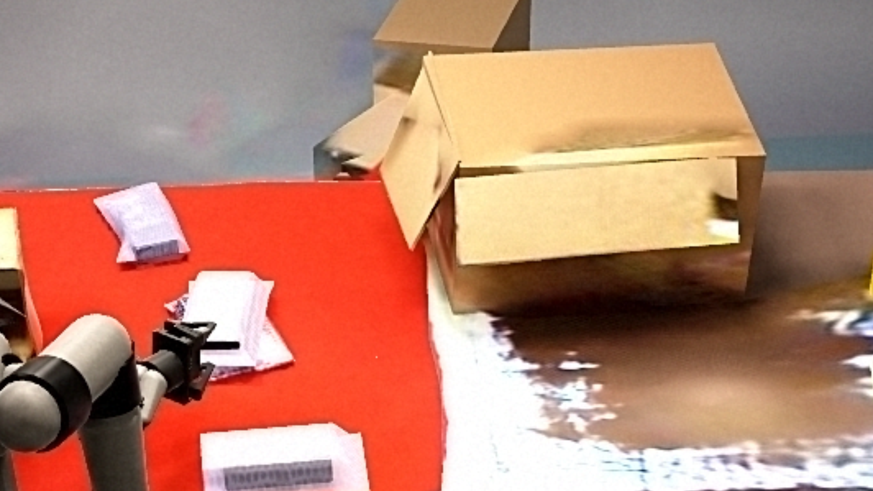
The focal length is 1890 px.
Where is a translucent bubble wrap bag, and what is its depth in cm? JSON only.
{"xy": [246, 457], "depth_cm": 270.2}
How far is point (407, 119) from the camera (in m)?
3.144
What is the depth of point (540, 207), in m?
2.870
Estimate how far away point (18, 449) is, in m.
2.083
